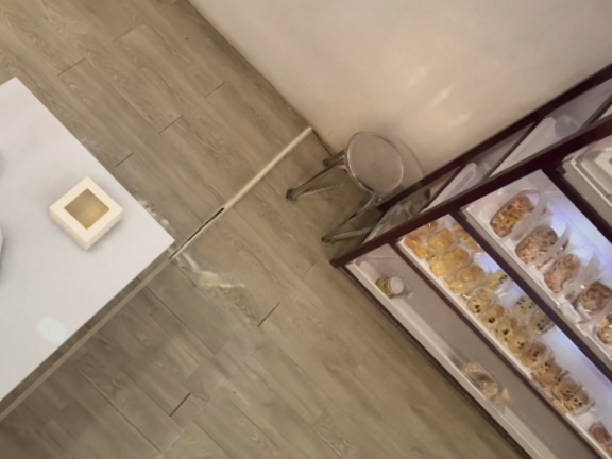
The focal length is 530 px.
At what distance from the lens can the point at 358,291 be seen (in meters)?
2.555

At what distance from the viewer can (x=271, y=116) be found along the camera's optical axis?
264.7 cm

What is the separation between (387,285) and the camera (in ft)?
8.104

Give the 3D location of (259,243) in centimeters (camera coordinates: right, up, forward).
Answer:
(-21.4, -6.6, 241.6)

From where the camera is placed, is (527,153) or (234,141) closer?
(527,153)

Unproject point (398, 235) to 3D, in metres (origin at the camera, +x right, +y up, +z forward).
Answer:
(0.358, -0.022, 2.077)

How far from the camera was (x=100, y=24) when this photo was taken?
7.903ft

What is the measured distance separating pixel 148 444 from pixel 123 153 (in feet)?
3.969

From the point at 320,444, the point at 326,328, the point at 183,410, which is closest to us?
the point at 183,410

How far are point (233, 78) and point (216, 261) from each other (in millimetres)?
955

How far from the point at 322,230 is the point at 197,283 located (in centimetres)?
67.9

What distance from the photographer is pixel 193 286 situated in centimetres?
223.1

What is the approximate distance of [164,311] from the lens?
7.046ft

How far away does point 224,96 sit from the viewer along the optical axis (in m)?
2.571

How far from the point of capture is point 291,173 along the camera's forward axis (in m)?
2.597

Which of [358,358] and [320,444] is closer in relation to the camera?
[320,444]

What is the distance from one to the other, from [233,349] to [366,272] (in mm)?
723
